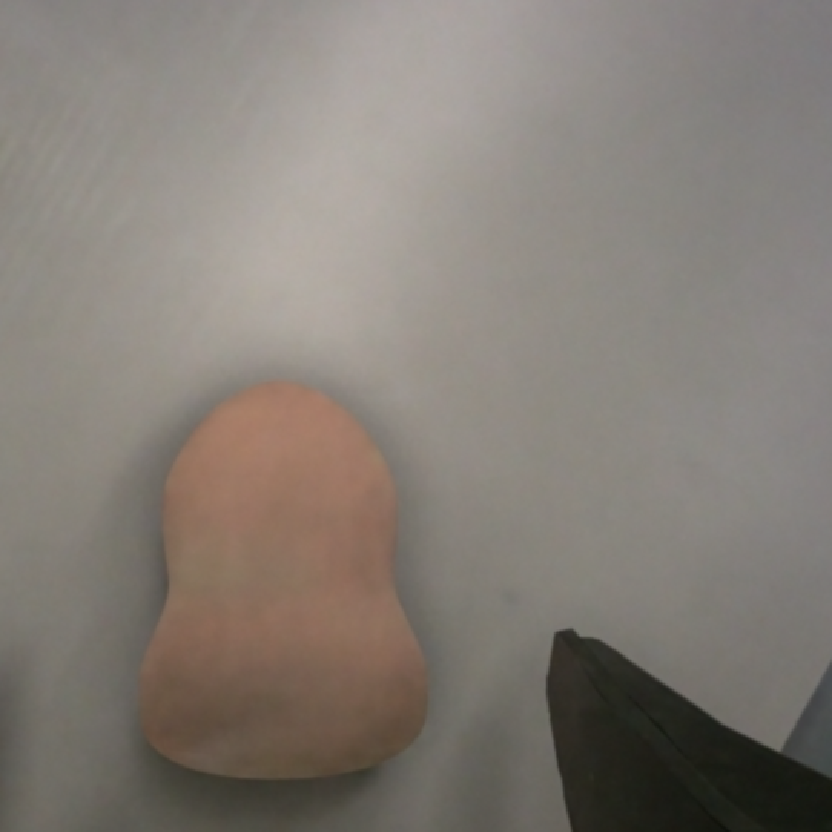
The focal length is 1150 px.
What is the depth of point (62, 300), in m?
0.185
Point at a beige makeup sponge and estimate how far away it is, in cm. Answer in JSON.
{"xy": [300, 475], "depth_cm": 15.1}
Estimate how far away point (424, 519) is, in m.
0.184
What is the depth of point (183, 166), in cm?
18.6
